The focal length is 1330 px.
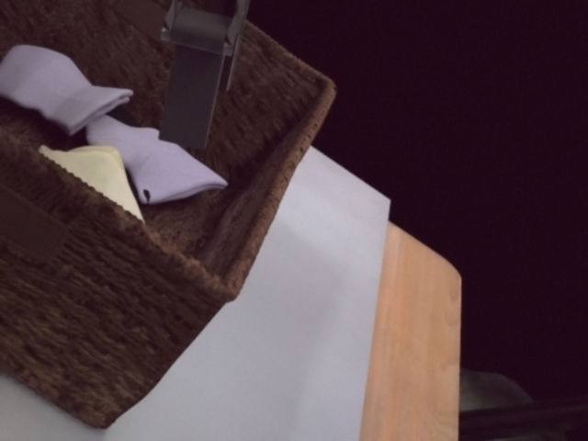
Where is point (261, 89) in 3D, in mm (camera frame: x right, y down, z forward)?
(-25, -101, 1023)

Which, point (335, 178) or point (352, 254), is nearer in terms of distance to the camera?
point (352, 254)

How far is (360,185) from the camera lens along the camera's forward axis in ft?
4.079

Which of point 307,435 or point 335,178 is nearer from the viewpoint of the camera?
point 307,435

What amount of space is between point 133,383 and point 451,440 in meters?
0.370

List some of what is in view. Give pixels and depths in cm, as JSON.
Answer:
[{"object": "purple sock", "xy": [41, 88], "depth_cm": 94.2}]

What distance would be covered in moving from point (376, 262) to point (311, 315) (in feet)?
0.526

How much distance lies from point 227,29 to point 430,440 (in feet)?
1.544

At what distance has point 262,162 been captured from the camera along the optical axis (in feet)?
3.440

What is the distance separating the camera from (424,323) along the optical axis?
44.87 inches

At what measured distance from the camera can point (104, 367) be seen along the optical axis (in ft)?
2.319

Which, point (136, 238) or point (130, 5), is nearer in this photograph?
point (136, 238)

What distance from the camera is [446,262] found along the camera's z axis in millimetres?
1283

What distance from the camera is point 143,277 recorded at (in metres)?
0.682

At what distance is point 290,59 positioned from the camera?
1011mm

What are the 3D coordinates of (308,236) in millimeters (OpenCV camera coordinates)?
(12, 13, 1083)

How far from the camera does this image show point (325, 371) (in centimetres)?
92.4

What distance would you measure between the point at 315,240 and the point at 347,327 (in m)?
0.112
